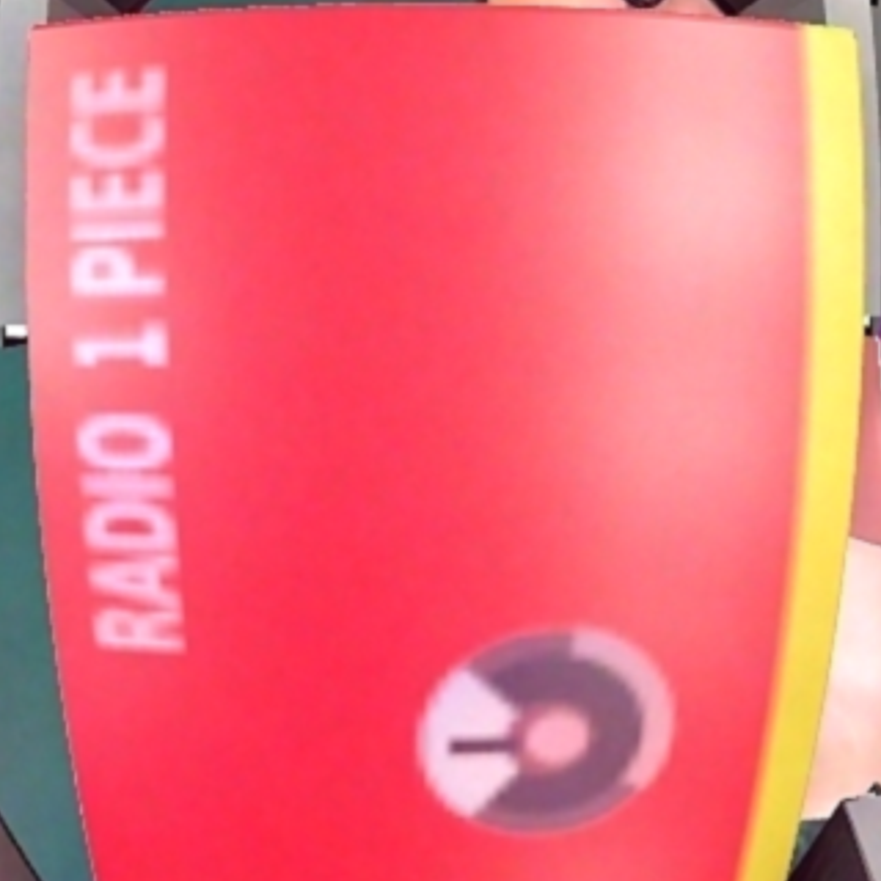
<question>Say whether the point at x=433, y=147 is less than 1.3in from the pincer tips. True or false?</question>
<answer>False</answer>
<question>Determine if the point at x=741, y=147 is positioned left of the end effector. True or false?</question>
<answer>False</answer>
